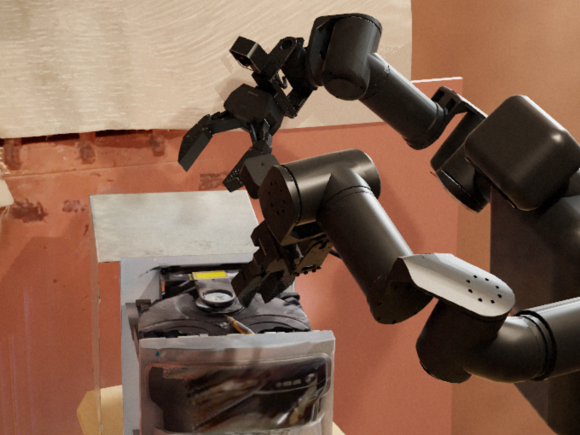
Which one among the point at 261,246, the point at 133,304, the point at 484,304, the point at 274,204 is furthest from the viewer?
the point at 133,304

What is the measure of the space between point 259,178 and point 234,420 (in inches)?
14.02

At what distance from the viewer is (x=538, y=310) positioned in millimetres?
2016

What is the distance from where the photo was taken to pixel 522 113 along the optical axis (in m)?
2.26

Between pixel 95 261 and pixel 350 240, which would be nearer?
pixel 350 240

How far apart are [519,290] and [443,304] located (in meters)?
0.43

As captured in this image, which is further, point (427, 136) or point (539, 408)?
point (427, 136)

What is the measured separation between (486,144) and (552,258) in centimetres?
17.1

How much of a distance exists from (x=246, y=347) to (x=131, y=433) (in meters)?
0.47

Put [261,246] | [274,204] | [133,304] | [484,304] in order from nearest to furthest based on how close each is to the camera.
[484,304]
[274,204]
[261,246]
[133,304]

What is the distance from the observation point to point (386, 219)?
2.05 m

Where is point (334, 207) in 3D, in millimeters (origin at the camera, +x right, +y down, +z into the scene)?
(53, -12, 2059)

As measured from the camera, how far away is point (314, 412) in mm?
2426

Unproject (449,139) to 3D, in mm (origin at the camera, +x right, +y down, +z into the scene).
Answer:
(260, -127, 2822)

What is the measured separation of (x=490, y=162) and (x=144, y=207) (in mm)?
816

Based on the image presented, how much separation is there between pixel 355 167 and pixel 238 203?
839 millimetres

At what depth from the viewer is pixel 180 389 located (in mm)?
2369

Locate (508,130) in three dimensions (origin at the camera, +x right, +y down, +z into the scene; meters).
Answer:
(0.284, -0.113, 2.255)

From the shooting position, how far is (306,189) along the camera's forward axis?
206.4 centimetres

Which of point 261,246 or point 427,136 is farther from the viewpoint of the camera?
point 427,136

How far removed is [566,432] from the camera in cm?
239.5

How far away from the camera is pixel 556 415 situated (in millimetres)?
2389

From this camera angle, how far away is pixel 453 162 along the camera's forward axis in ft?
8.25
